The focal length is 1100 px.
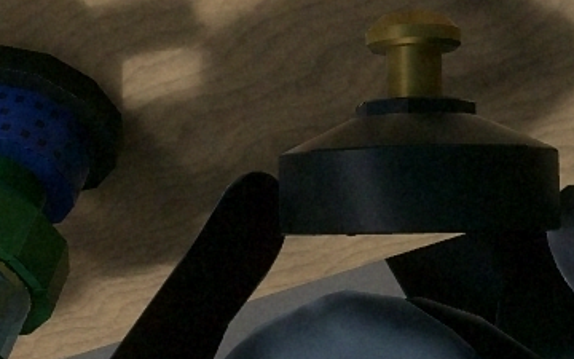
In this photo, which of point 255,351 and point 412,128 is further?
point 412,128

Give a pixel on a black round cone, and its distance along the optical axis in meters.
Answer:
(428, 176), 0.121 meters

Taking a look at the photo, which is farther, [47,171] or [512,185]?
[47,171]

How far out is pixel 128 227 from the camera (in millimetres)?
441

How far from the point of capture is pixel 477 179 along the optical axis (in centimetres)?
12.1

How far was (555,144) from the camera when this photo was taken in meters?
0.356

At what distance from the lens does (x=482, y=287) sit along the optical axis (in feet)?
2.344

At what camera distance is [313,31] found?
1.117 ft

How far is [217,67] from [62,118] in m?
0.056

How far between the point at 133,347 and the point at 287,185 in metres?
0.026

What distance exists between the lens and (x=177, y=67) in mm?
365

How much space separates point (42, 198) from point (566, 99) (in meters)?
0.176

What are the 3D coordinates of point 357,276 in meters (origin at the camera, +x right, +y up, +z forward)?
(0.113, -0.154, 1.742)

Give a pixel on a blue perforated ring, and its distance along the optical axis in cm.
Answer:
(16, 136), 36.0 cm

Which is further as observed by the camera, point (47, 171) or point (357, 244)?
point (357, 244)

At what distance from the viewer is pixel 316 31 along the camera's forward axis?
1.116 feet

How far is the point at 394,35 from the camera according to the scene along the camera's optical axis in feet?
0.438

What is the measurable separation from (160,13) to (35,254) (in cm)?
8.5

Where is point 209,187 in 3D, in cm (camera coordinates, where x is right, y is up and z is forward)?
(-2.9, -0.3, 41.1)
